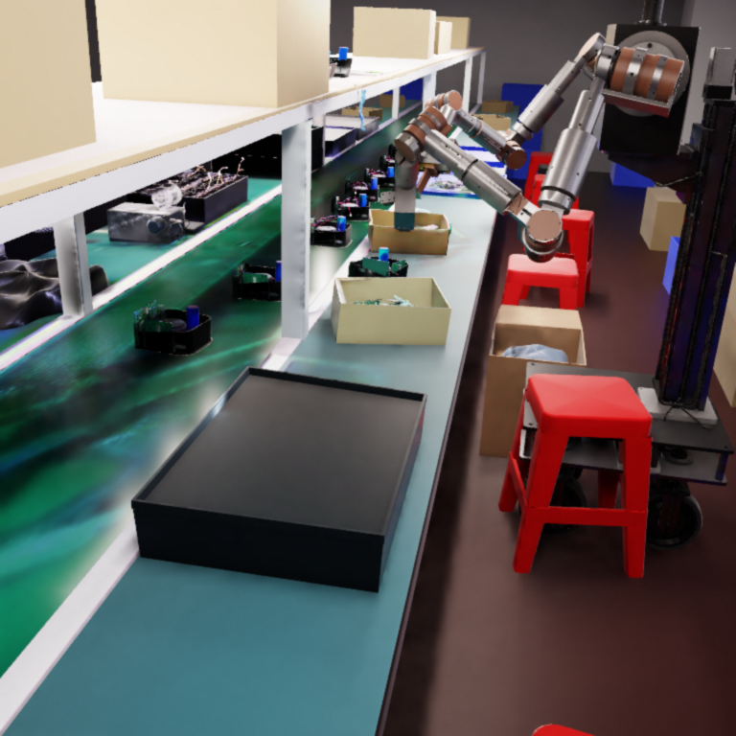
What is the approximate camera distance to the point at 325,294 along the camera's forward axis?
74.77 inches

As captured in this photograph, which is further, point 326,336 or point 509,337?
point 509,337

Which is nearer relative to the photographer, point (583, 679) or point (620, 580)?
point (583, 679)

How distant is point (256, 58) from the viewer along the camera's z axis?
1338 mm

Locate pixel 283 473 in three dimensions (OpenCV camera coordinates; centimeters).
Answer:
(-10.3, 12.9, 101.5)

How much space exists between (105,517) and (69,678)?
279 millimetres

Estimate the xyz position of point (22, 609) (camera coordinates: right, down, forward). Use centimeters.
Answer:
(-35.9, 25.1, 86.9)

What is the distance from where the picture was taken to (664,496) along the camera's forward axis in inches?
87.86

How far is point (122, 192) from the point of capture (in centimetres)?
84.4

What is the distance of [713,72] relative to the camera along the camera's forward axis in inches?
77.24

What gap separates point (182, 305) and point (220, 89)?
22.30 inches

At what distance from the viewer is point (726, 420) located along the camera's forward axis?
3.166 m

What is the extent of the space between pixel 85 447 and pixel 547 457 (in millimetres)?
1268

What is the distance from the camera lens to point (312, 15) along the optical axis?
59.58 inches

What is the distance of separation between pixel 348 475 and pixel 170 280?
110.4cm

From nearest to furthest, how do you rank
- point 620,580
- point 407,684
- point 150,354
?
1. point 150,354
2. point 407,684
3. point 620,580

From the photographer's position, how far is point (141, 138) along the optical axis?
0.973 m
